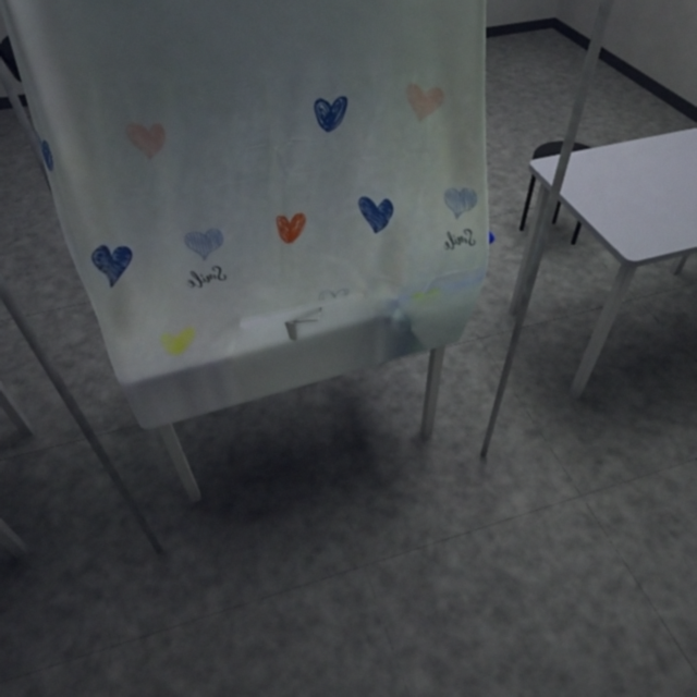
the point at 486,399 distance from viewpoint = 2.36 metres.
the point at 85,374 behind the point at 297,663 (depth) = 0.77 metres.
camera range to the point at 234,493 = 2.10 metres.
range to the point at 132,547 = 1.97 metres.
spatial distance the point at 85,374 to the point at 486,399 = 1.67 metres.
